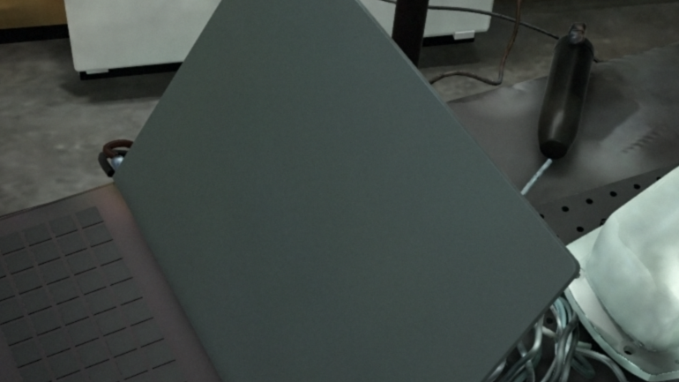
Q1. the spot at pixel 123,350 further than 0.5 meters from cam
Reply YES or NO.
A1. YES

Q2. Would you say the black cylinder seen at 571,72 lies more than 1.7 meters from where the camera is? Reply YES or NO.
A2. NO

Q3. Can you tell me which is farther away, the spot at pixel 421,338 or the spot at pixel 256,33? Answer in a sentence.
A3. I'd go with the spot at pixel 256,33.

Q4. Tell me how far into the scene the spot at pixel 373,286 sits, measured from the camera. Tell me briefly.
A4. Close to 0.675 meters.

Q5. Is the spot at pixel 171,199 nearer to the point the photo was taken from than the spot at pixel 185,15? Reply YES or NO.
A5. YES

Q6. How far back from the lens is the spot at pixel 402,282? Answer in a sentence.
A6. The spot at pixel 402,282 sits about 0.659 meters away.

